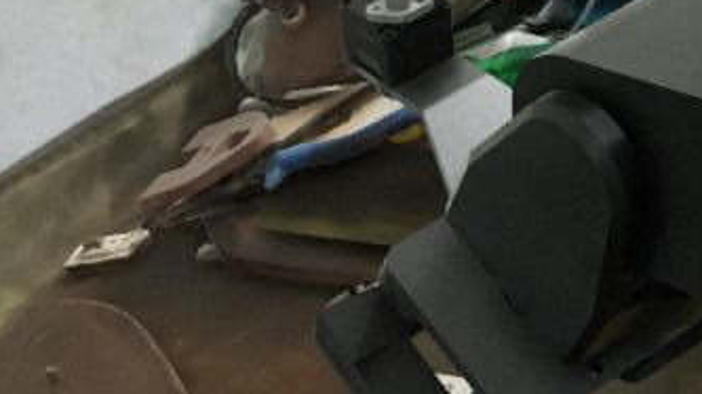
distance between the surface at x=403, y=182 and the surface at x=135, y=338: 18 cm
the surface at x=403, y=182 distance to camera: 98 cm
closer to camera (the surface at x=652, y=142 vs the surface at x=135, y=338): The surface at x=652, y=142
estimated depth of the surface at x=656, y=317: 47 cm
farther from camera (the surface at x=329, y=352 vs the surface at x=665, y=161): The surface at x=329, y=352
point-to-point distance the surface at x=665, y=161–the surface at x=656, y=317: 7 cm
